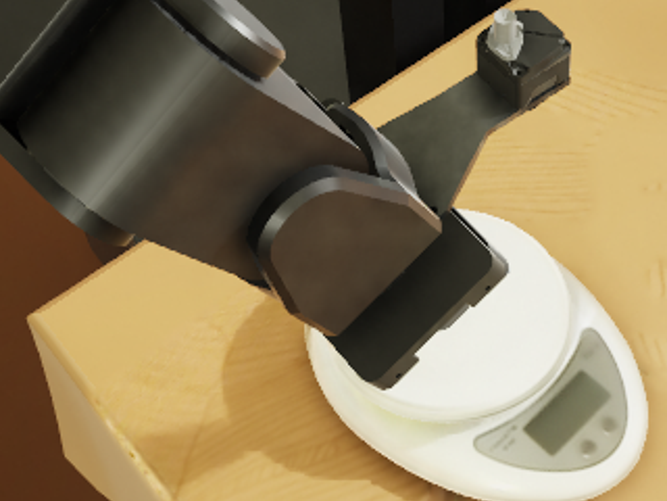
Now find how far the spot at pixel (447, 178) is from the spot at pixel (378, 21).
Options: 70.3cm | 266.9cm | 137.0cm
70.3cm

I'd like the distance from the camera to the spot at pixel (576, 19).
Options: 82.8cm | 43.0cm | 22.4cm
82.8cm

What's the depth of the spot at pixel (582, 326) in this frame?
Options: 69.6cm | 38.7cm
69.6cm

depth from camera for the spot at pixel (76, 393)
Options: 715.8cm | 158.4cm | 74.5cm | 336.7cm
74.5cm

